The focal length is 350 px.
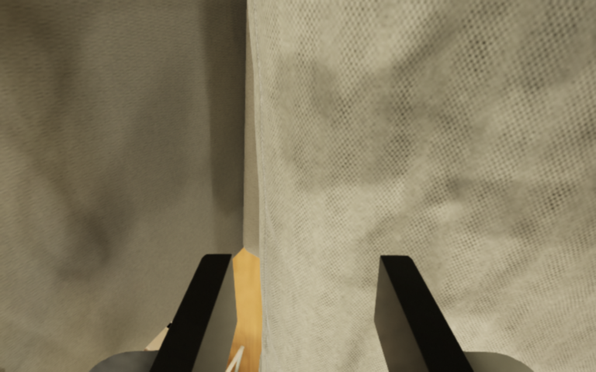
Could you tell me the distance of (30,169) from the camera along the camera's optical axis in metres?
0.290

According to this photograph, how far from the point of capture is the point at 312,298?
0.171 m

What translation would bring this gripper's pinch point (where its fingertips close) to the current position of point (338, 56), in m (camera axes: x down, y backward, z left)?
(-0.066, -0.016, -0.010)

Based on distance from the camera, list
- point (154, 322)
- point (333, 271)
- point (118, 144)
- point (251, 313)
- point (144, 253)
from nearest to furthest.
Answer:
point (333, 271) → point (118, 144) → point (144, 253) → point (154, 322) → point (251, 313)

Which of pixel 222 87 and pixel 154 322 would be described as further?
pixel 154 322

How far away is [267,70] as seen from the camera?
13.1 centimetres

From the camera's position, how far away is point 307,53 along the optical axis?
0.114 meters

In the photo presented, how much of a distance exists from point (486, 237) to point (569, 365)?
0.106 meters

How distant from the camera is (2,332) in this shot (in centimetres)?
31.3

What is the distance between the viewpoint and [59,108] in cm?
29.4

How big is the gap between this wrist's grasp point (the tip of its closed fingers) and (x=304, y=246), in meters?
0.065

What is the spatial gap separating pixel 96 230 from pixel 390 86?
1.180ft

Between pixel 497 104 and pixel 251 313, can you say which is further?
pixel 251 313

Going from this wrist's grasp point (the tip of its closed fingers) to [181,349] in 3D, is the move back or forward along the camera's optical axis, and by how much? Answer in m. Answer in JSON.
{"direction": "back", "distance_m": 0.034}

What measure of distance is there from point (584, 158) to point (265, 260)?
0.154 meters

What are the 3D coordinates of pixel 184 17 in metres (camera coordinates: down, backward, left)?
(-0.182, -0.377, 0.123)

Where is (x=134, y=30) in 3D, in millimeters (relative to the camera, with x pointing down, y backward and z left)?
(-148, -331, 155)

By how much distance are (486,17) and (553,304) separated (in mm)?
121

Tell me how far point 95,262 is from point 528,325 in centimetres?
39.0

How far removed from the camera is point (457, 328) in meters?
0.163

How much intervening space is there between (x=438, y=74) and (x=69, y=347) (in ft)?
1.491

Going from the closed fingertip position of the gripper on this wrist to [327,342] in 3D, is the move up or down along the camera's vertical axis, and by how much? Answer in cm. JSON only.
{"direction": "down", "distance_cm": 5.7}

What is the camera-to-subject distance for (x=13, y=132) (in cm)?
27.0

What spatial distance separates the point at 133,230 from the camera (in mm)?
409

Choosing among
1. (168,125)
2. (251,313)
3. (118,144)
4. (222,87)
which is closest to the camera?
(118,144)

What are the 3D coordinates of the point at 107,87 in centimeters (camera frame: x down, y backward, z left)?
(-9.2, -32.6, 17.8)
